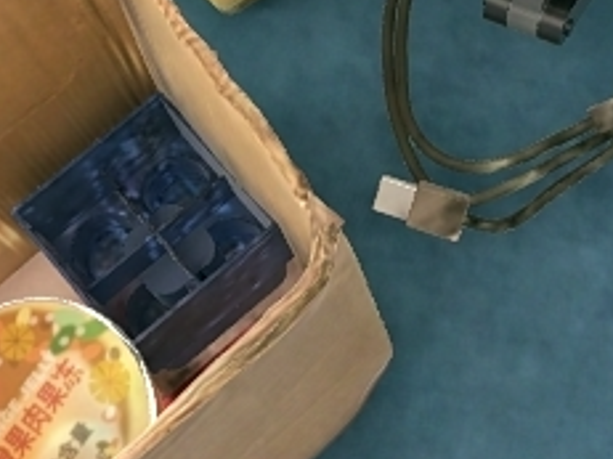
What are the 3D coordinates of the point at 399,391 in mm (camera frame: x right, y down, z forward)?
(33, 58, 495)

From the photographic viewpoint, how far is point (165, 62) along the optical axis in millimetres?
418

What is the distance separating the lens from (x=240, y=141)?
0.397 metres

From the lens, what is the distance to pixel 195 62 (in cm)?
37.8

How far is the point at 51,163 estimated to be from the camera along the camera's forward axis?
1.569 ft

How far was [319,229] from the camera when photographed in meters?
0.352

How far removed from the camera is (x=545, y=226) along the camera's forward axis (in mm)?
505

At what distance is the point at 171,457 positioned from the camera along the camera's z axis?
1.200 ft

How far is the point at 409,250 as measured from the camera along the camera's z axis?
510 mm

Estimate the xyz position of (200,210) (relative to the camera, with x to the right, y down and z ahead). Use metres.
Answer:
(-0.036, -0.006, 0.485)

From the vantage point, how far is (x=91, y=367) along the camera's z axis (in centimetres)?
44.6

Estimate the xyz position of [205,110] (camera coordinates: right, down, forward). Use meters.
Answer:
(-0.029, -0.035, 0.411)
